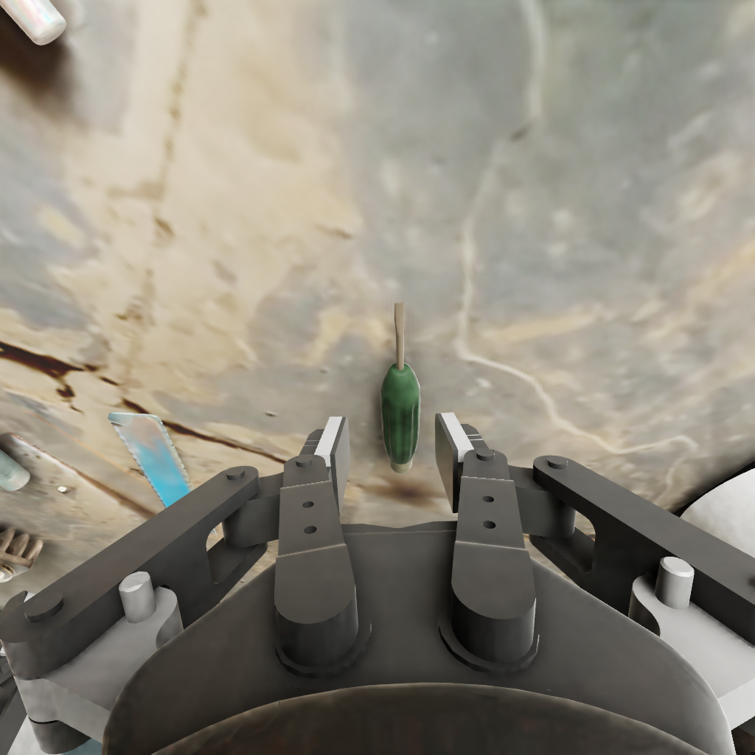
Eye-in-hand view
what's the side-to-side gap from the fingers to the spot at pixel (330, 385)
Answer in inches. Use signs: + is left.
Answer:
+1.0
Relative to my fingertips, how far to the side is the spot at pixel (137, 499) in inches? Count left as positive.
Answer:
+6.1
In the wrist camera image, what side-to-side and up-down translation aligns the tool tip with the spot at pixel (367, 348) in inches? Positive means left and up.
Answer:
[+0.4, +1.4]
Robot, how far forward along the tool axis is the spot at pixel (137, 499) from your fingertips in inches?
Answer:
2.7
In 3D, how far are the fingertips from the small green handled screwdriver in inches?
Answer:
0.4
